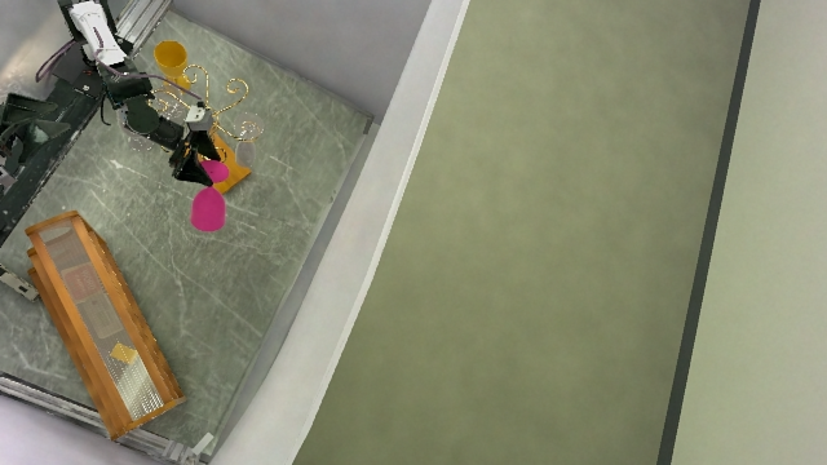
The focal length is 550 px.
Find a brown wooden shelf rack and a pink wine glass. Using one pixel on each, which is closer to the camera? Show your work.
Brown wooden shelf rack: pixel (91, 326), depth ≈ 118.3 cm
Pink wine glass: pixel (215, 211), depth ≈ 131.6 cm
Comparison: 118.3 < 131.6
Closer: brown wooden shelf rack
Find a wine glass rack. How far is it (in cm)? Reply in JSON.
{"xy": [234, 177], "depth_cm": 161.7}
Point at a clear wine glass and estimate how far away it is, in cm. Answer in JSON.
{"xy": [248, 127], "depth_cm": 134.8}
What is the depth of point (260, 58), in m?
1.75
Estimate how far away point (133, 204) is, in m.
1.54
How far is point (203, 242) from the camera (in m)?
1.57
